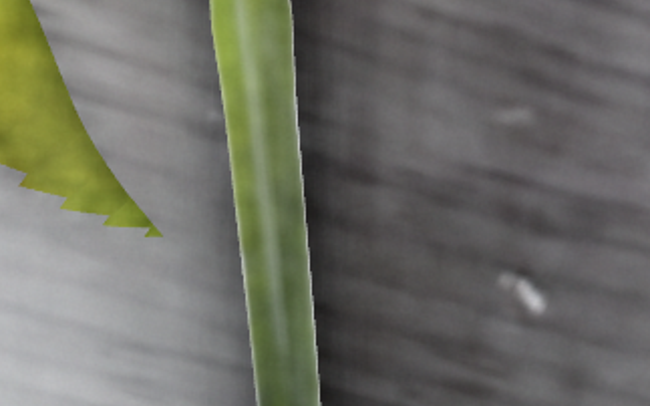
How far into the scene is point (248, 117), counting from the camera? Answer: Approx. 8.1cm
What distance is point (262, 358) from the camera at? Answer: Approx. 9.0cm
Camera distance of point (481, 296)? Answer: Approx. 10.1cm
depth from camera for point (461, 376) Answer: Approx. 10.3cm
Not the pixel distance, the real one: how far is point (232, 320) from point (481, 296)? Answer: Approx. 2.0cm
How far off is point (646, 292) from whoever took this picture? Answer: Approx. 10.2cm
